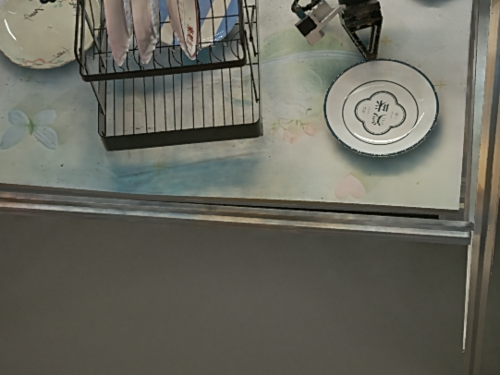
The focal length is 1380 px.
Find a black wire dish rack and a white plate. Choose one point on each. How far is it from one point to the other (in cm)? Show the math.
Black wire dish rack: pixel (117, 140), depth ≈ 235.5 cm
White plate: pixel (365, 117), depth ≈ 240.0 cm
Difference across the image ≈ 42.7 cm
Depth difference = 240.0 - 235.5 = 4.5 cm
Total distance = √(difference across the image² + depth difference²) = √(42.7² + 4.5²) = 42.9 cm
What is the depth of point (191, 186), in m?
2.365
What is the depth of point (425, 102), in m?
2.399
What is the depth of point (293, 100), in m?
2.435
